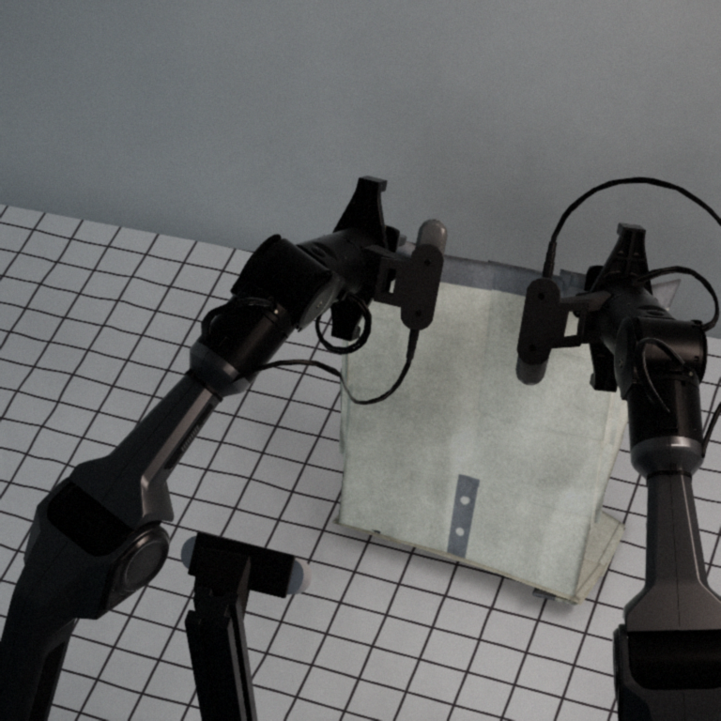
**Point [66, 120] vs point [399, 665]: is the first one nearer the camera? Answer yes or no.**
No.

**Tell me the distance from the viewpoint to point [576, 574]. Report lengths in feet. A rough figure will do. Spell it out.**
Seven feet.

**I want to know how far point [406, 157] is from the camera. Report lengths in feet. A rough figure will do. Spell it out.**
Eight feet.

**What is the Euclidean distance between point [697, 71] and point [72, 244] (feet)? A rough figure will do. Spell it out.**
Three feet.

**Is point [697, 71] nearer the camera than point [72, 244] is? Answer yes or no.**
Yes.

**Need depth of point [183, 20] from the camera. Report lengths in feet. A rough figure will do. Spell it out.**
Seven feet.

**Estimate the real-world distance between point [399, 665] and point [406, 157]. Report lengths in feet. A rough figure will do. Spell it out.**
Two feet.

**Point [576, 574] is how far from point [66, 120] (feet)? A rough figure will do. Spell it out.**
Three feet.

